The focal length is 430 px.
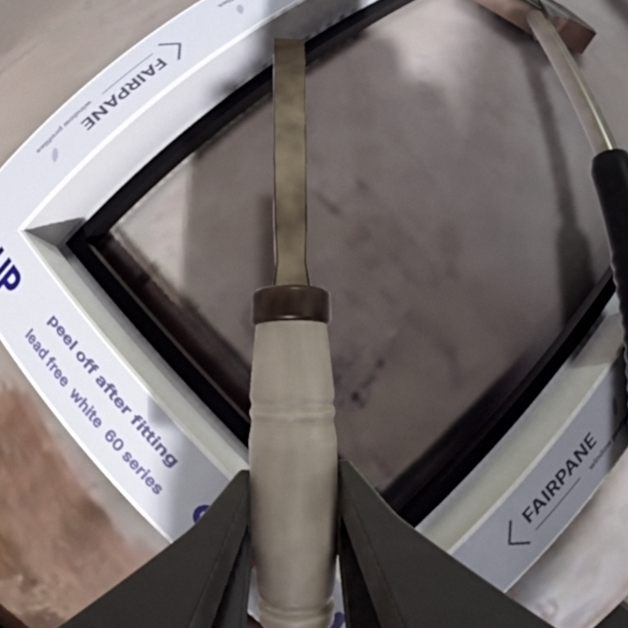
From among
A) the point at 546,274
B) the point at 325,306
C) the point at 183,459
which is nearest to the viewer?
the point at 325,306

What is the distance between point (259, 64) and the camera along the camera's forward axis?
0.573 ft

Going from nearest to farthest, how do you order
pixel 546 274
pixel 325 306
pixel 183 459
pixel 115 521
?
pixel 325 306, pixel 183 459, pixel 115 521, pixel 546 274

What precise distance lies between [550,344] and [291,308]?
13.1 cm

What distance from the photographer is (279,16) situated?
0.502 ft

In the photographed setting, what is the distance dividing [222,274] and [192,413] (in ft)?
0.182

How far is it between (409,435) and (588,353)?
8.6 cm

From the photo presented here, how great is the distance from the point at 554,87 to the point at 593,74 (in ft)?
0.134

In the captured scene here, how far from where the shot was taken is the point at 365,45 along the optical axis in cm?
18.6

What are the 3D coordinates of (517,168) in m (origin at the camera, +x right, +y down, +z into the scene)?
(0.095, -0.070, 0.182)

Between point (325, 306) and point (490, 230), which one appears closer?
point (325, 306)

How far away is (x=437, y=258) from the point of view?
0.174m

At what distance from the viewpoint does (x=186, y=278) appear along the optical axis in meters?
0.168

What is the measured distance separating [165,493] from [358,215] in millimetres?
128

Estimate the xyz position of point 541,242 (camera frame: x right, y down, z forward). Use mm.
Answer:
(103, -34, 177)

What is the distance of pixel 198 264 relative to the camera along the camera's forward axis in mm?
169

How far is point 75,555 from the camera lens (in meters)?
0.150

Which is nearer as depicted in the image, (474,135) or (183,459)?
(183,459)

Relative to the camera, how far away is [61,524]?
152 millimetres

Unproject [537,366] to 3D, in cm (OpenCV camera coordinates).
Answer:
(9.4, 2.0, 16.5)

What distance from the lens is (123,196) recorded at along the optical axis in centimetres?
16.1

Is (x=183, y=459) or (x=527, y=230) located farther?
(x=527, y=230)

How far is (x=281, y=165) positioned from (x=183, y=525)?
11.6 cm
